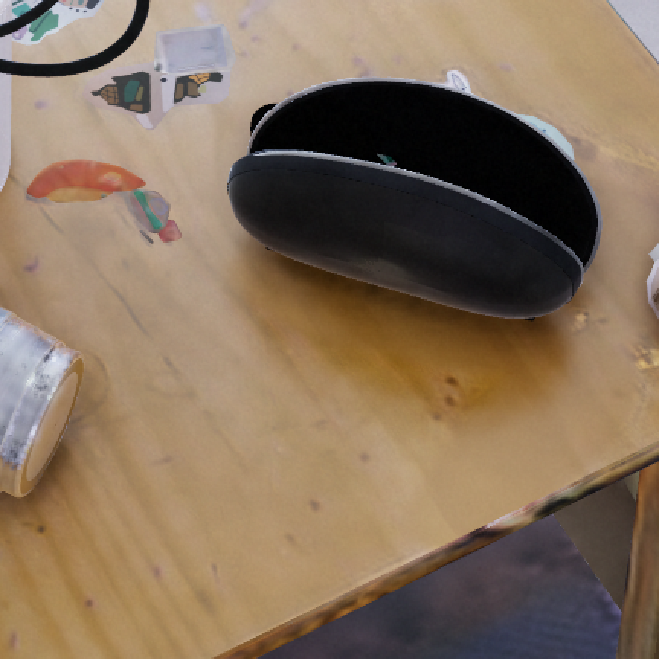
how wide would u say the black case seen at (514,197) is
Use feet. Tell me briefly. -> Close to 0.3 feet.
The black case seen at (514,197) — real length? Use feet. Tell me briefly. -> Estimated 0.5 feet.
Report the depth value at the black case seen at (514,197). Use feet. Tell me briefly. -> Looks like 4.2 feet.
